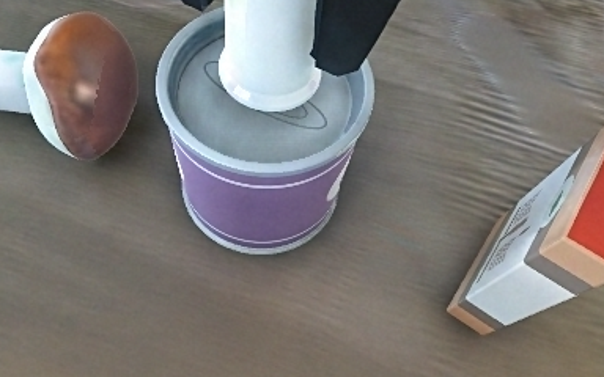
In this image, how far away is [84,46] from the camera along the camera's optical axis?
16.3 centimetres

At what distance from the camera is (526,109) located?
0.740 feet

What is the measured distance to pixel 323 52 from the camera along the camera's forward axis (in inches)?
4.22

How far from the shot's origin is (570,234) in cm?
11.2

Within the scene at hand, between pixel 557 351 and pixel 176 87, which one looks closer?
pixel 176 87

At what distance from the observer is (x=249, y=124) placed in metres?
0.139

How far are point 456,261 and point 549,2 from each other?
0.539 ft

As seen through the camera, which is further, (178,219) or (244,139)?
(178,219)

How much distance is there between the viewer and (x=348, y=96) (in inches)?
5.80

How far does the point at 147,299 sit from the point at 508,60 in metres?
0.201

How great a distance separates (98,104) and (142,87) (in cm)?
4.7

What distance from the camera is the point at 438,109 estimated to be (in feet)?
0.723

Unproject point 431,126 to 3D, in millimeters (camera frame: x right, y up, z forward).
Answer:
(57, 27, 215)

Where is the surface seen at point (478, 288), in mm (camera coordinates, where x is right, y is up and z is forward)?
(56, -32, 150)

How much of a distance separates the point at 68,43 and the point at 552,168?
20.0cm

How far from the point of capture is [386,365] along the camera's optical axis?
0.163m

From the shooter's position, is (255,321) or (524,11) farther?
(524,11)

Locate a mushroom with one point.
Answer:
(90, 96)
